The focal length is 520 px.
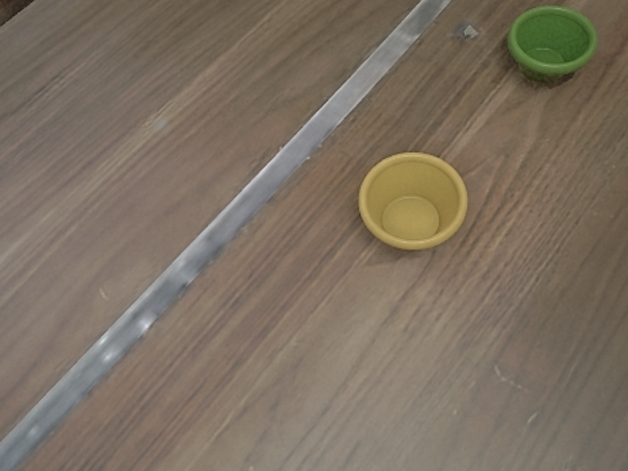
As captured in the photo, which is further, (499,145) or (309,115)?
(309,115)

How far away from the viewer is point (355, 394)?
25.8 centimetres

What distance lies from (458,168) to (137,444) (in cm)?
23.2

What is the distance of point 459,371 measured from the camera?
0.841 feet

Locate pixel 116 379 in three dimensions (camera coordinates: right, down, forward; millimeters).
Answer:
(-105, 77, 278)

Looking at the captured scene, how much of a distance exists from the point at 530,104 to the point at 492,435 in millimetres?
197

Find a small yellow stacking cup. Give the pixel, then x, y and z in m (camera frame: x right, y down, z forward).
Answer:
(393, 188), at (0.045, -0.027, 0.291)

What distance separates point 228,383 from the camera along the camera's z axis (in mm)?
269

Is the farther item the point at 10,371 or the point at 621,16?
the point at 621,16

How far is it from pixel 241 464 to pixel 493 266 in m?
0.165

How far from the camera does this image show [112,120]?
35.4 centimetres

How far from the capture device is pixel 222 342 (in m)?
0.279

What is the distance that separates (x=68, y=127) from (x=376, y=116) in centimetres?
20.9

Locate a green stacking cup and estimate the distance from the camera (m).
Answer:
[570,47], 0.317 m

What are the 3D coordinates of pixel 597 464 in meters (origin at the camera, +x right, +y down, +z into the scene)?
(0.130, 0.105, 0.232)

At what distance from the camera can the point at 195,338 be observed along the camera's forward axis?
0.282 m

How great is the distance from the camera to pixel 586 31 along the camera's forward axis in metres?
0.304

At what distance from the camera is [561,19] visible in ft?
1.032

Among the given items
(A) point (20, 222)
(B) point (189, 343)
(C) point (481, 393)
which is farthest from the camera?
(A) point (20, 222)
